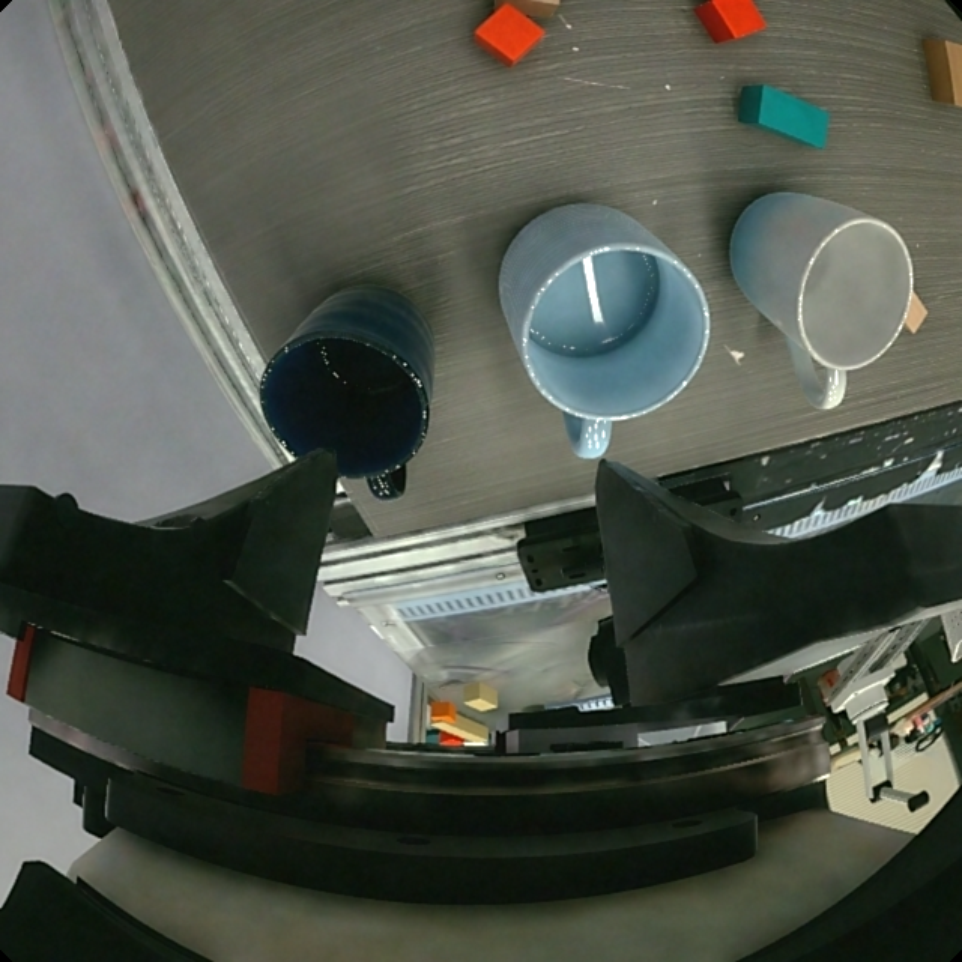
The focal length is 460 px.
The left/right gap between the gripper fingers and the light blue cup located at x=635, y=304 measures 4 inches right.
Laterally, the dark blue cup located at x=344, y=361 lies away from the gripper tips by 3 inches left.
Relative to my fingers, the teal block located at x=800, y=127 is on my right.
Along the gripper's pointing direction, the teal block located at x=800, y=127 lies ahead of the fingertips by 7 inches.
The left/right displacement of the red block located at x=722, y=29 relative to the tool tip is 5 inches right.
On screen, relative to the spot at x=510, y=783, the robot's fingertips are higher.
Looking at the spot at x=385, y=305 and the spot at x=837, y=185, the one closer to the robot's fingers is the spot at x=385, y=305.
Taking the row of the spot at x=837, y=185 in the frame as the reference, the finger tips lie below it.
